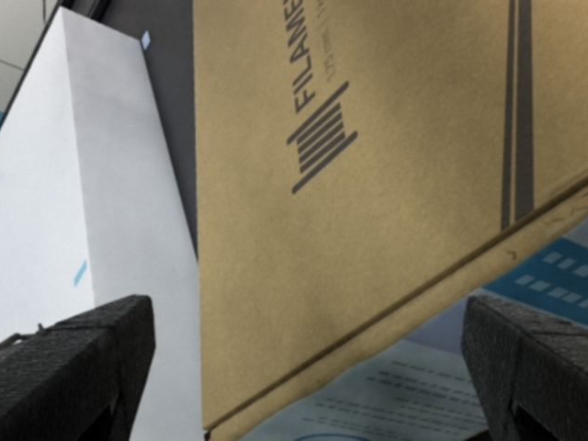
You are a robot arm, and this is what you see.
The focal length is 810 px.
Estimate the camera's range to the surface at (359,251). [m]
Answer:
0.205
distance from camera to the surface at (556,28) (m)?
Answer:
0.171
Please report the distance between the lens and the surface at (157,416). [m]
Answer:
0.331
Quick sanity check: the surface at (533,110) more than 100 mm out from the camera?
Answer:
Yep
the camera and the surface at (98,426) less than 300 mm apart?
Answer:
Yep
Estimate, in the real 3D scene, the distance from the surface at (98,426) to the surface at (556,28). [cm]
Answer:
12.2
